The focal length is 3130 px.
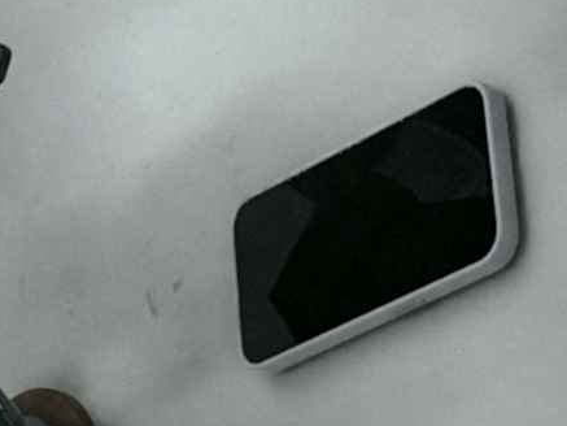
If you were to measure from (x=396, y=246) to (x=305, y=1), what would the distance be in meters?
0.137

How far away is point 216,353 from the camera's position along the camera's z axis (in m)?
1.278

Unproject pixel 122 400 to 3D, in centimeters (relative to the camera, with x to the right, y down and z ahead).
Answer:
(-6.8, 7.9, 132.1)

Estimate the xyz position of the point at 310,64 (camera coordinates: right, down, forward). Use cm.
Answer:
(1.1, -6.0, 126.7)

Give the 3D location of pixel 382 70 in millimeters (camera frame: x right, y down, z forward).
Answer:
(39, -56, 1232)

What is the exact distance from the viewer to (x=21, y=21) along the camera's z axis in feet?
4.717

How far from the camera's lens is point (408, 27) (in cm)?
122.5

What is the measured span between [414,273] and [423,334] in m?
0.024

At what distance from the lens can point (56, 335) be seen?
1.367m

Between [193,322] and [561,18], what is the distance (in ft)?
0.742

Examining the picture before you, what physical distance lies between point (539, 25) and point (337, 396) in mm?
165

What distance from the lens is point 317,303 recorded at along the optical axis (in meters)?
1.218

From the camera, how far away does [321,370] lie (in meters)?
1.225

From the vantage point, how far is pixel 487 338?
1.155 meters

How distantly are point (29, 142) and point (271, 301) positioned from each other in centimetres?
21.7

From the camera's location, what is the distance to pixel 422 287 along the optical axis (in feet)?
3.846

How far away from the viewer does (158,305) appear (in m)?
1.314
